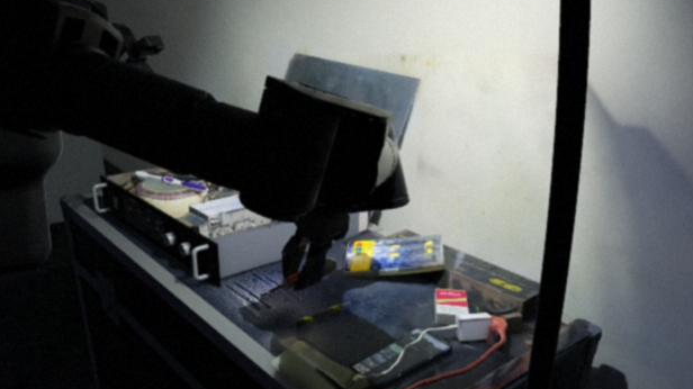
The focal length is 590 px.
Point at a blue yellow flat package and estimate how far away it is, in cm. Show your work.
Pixel: (377, 252)
Edge pixels: (345, 261), (443, 252)
Size in the image = sqrt((443 - 345)^2 + (261 - 252)^2) = 98 px
Actual size: about 19.6 cm
Distance from the camera = focal length * actual size / size in the image = 590 * 19.6 / 98 = 118.0 cm
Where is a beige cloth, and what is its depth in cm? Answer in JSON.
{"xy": [316, 383], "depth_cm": 86.0}
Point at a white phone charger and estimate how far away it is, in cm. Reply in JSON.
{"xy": [473, 328], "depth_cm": 99.0}
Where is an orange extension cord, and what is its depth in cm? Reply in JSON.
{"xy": [500, 337], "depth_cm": 96.9}
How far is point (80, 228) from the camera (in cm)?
141.5
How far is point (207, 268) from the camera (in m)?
1.120
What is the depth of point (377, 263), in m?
1.174
